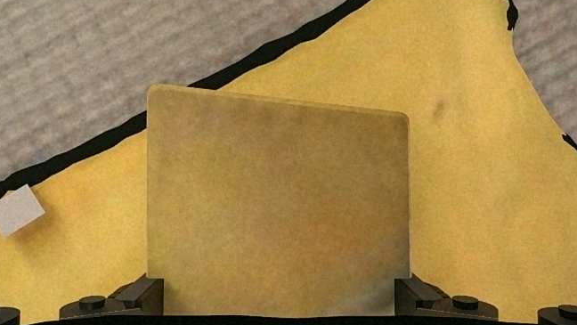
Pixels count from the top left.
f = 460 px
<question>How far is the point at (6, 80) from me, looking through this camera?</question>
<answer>19.9 cm</answer>
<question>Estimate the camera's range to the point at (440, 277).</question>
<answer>20.4 cm</answer>
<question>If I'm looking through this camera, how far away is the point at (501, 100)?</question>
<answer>20.1 cm</answer>
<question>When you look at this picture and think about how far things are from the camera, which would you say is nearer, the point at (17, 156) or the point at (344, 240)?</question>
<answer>The point at (344, 240)</answer>
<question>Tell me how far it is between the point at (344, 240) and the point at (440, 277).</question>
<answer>10.1 cm</answer>
